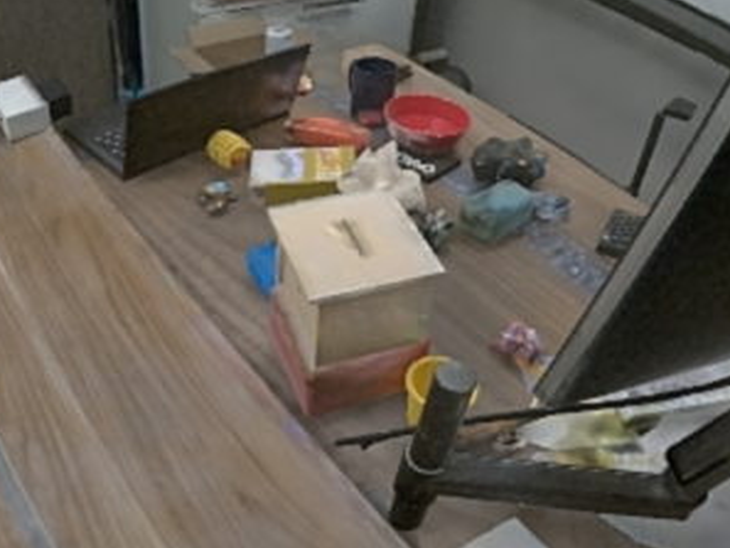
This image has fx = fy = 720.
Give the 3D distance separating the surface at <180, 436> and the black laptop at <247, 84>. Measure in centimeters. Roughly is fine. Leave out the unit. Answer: 67
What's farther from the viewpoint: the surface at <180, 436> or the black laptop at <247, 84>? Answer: black laptop at <247, 84>
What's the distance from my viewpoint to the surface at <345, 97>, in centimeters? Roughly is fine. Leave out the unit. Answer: 137
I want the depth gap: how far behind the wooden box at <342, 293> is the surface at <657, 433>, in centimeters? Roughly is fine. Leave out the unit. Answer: 14
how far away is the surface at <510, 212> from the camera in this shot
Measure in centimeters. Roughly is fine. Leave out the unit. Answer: 104
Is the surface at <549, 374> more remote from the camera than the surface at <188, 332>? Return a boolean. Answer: False
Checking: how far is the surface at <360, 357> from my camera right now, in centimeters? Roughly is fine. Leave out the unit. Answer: 75
